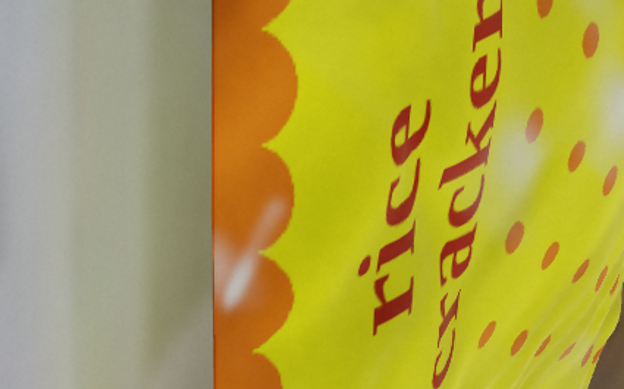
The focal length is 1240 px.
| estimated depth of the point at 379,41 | 0.123 metres |
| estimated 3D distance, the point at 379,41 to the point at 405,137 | 0.012 metres |
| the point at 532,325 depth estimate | 0.178 metres |
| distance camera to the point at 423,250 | 0.140 metres |
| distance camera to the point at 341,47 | 0.121 metres |
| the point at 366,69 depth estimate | 0.123 metres |
